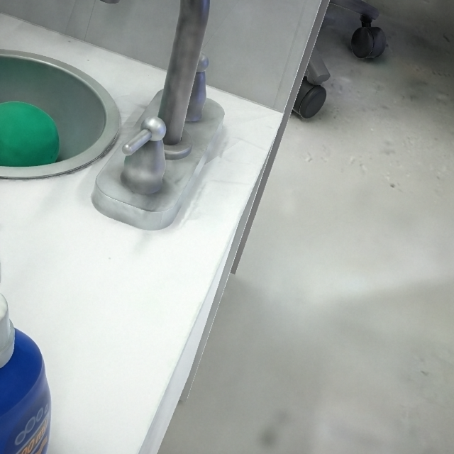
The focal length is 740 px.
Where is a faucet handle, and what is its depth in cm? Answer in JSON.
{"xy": [145, 175], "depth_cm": 48.2}
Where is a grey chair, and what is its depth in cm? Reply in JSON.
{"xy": [363, 42], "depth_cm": 175.1}
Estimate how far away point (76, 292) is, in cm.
43.6
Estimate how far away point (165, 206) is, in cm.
48.7
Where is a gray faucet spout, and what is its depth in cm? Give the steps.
Location: (181, 79)
Edge pixels: (167, 68), (195, 73)
Size in the image = sqrt((195 - 167)^2 + (73 - 68)^2) = 28 px
Real size: about 1.9 cm
Depth = focal length * real size / size in the image = 740 * 1.9 / 28 = 50.2 cm
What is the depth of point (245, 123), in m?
0.613
